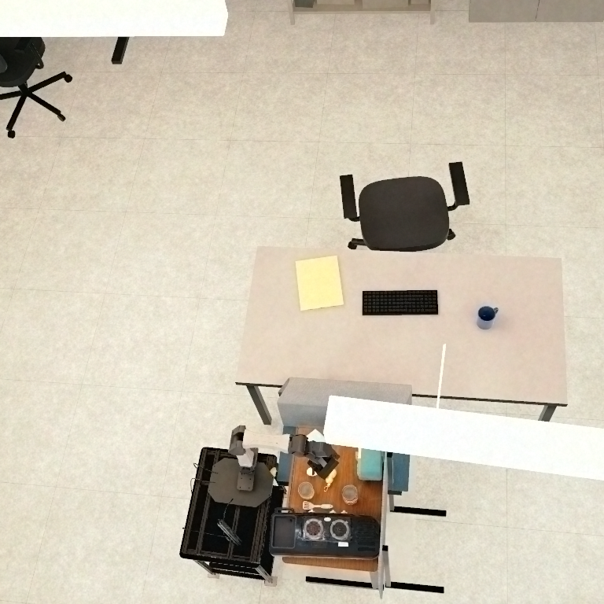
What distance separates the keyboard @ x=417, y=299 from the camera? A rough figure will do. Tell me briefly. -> About 12 ft from the camera.
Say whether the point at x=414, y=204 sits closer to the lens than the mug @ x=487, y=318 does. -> no
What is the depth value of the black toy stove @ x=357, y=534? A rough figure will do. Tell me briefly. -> About 11 ft.
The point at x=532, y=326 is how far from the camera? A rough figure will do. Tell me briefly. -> It's 12 ft away.
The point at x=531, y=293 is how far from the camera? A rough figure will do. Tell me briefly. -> The depth is 12 ft.
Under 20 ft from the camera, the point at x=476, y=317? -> yes
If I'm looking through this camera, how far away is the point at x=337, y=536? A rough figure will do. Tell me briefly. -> 11 ft or so.
